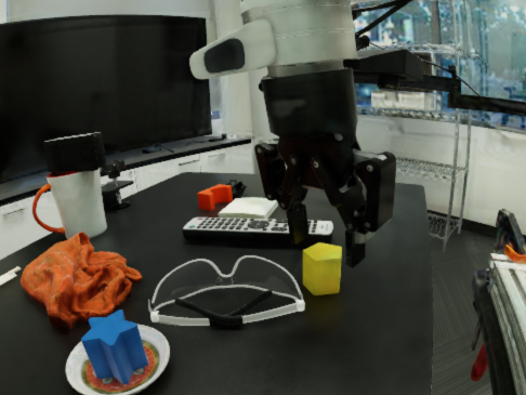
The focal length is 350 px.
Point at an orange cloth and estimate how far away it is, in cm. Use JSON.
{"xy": [68, 271], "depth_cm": 34.9}
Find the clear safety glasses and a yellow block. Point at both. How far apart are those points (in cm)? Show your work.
Clear safety glasses: pixel (254, 278), depth ≈ 35.3 cm
Yellow block: pixel (323, 272), depth ≈ 32.5 cm
Difference in the image plane ≈ 6.4 cm
Depth difference = 35.3 - 32.5 = 2.8 cm
Straight-line distance = sqrt(difference in the image plane^2 + depth difference^2) = sqrt(6.4^2 + 2.8^2) = 7.0 cm
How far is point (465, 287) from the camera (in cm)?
170.2
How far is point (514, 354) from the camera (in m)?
0.234
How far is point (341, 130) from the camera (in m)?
0.246
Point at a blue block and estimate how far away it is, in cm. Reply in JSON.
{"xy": [113, 345], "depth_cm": 22.1}
